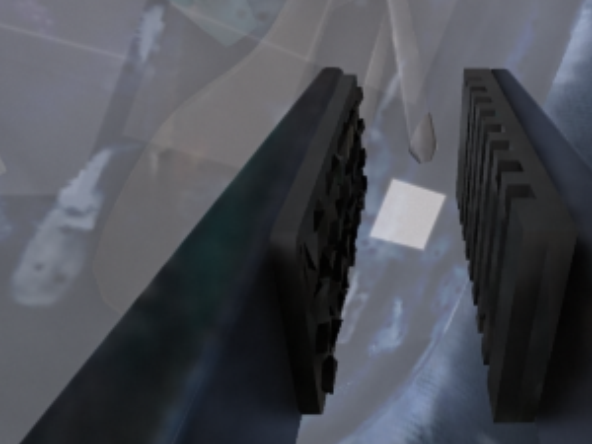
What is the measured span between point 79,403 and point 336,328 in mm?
27

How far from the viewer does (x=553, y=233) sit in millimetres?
27

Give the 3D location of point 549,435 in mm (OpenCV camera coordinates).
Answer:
(22, 18, 36)

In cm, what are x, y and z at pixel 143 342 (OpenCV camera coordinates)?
(-0.7, 0.6, 2.7)

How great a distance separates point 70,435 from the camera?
2.4 cm

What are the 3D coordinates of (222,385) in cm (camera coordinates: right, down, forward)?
(-0.3, 0.8, 2.8)

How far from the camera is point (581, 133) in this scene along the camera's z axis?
103 mm

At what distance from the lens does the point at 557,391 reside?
33 millimetres

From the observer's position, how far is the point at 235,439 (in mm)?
31

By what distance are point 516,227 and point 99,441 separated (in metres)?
0.03

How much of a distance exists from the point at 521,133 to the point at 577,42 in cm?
10.9

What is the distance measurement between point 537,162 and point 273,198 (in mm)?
24

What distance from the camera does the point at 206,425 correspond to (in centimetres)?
2.6

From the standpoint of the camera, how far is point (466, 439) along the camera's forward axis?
0.13 meters

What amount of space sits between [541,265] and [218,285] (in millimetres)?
23

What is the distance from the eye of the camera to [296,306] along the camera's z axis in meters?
0.04

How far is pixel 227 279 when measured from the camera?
0.03 m
